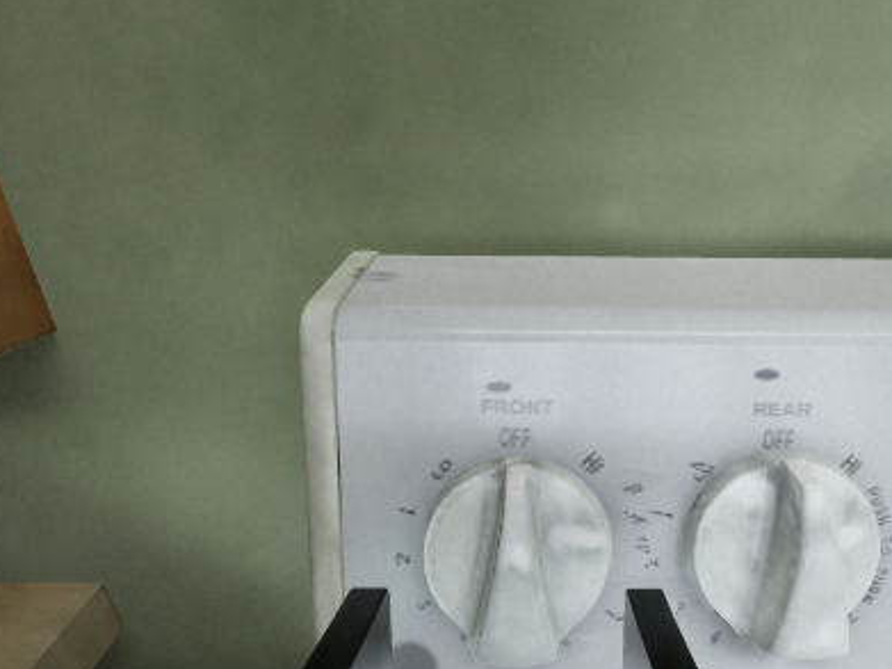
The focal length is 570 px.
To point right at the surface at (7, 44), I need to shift 21.1cm to the left and 16.6cm up.
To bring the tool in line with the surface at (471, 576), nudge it left.
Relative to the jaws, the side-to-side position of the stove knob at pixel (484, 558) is 0.8cm to the left.
